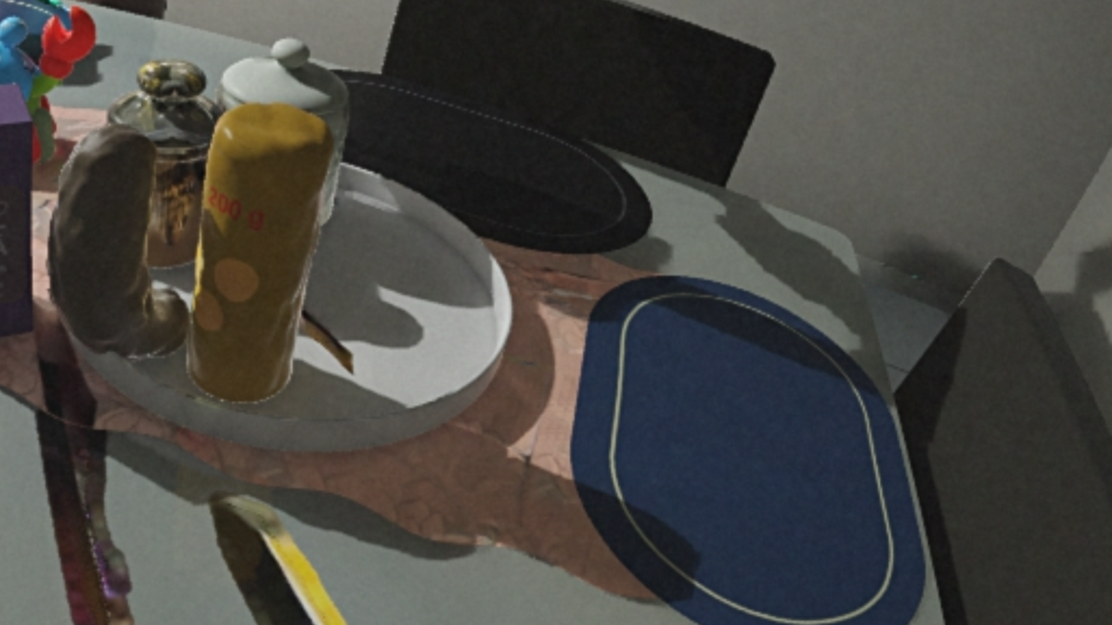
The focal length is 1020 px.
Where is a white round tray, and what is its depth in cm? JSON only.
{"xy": [423, 326], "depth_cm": 79.2}
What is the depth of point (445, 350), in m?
0.778
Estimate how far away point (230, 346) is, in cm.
63.5
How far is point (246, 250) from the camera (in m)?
0.588
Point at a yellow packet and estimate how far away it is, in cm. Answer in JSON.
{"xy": [269, 179], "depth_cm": 55.6}
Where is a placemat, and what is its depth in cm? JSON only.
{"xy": [826, 545], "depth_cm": 74.3}
